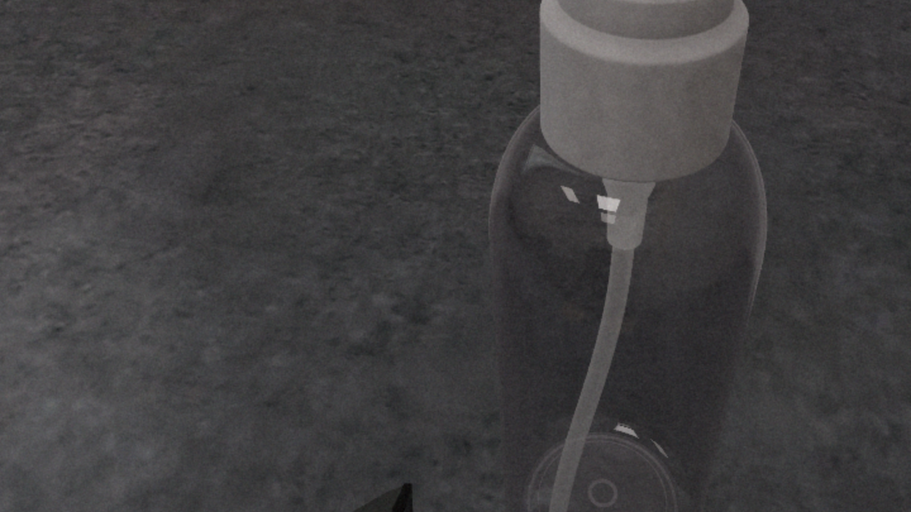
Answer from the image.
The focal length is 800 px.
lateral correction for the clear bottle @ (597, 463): 6 millimetres to the right
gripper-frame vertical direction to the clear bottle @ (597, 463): down
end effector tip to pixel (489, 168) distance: 158 millimetres
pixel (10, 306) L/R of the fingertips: left
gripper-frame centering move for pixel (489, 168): 18 millimetres to the left; 19 millimetres down
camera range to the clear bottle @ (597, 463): 113 millimetres
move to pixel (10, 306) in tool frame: 133 millimetres to the left; 37 millimetres down; 106 millimetres forward
